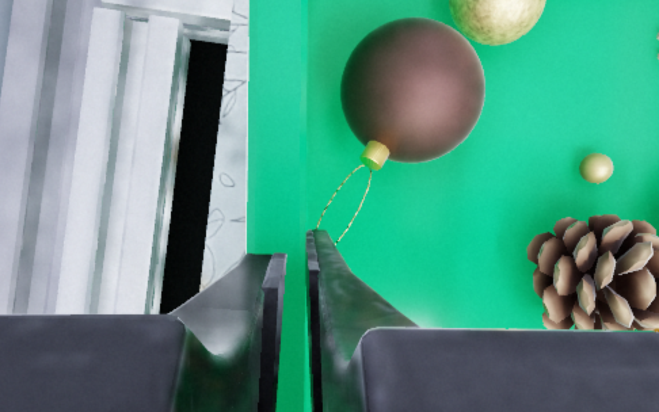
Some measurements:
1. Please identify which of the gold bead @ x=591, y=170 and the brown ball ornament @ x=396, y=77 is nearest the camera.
The brown ball ornament
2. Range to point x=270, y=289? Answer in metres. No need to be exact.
~0.10 metres
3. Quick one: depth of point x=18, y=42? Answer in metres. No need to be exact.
~0.22 metres
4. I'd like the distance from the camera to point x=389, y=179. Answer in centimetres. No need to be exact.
~18 centimetres
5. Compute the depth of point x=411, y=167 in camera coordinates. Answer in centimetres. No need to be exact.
~18 centimetres
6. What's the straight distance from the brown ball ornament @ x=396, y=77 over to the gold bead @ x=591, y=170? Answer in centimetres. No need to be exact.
~8 centimetres
